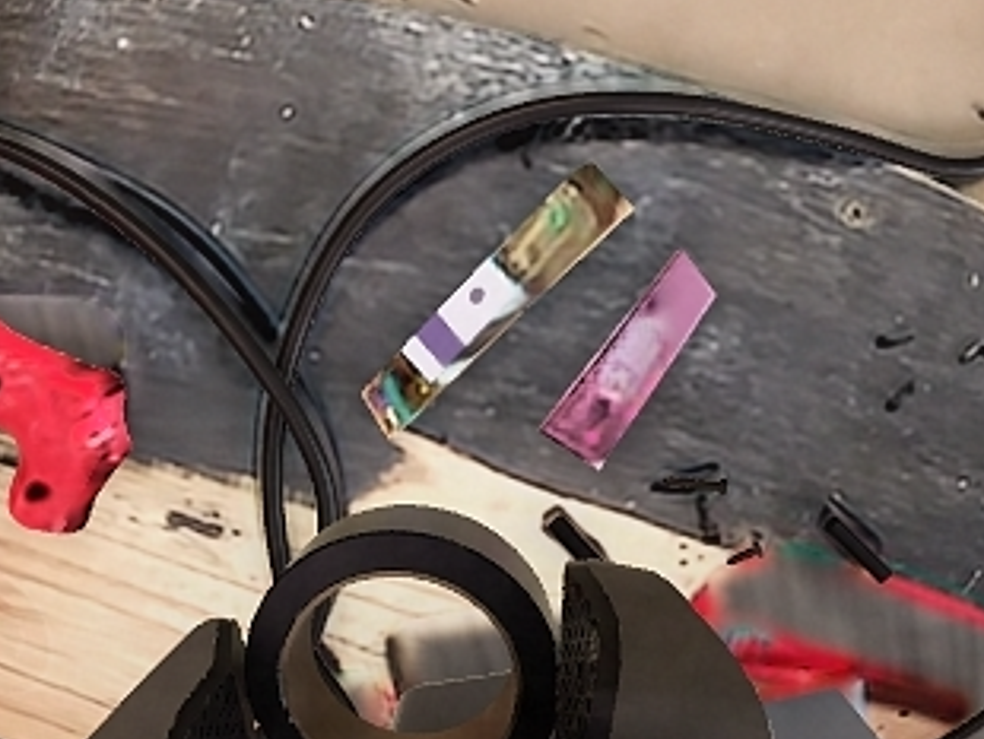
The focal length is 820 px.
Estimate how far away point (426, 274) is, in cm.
23.4
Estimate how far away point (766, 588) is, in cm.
25.3
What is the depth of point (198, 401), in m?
0.242
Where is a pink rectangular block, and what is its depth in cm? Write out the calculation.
Location: (633, 340)
Edges: (568, 450), (693, 263)
Size in the image = sqrt((693 - 568)^2 + (450 - 263)^2) = 225 px
Actual size: about 6.4 cm
Distance = focal length * actual size / size in the image = 820 * 6.4 / 225 = 23.3 cm
